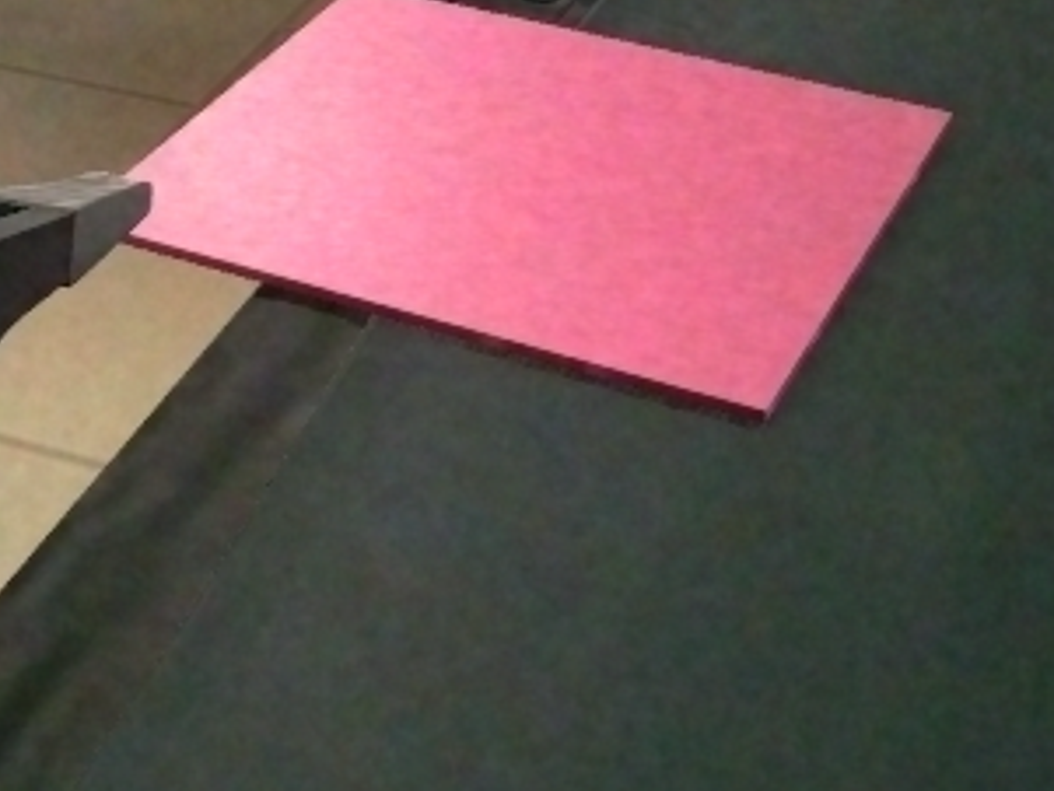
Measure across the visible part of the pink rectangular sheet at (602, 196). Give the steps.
True size ≈ 13.0 cm
Opposite edges: (224, 92), (860, 268)
Size in pixels = √((860 - 224)² + (268 - 92)²) = 660 px
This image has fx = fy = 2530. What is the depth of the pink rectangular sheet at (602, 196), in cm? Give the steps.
Distance = focal length · true size / size in pixels = 2530 · 13.0 / 660 = 49.8 cm
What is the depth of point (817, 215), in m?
0.462
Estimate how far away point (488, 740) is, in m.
0.340
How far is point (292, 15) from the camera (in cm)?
235.4
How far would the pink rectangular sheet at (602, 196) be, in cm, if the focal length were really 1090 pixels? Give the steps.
Distance = focal length · true size / size in pixels = 1090 · 13.0 / 660 = 21.5 cm
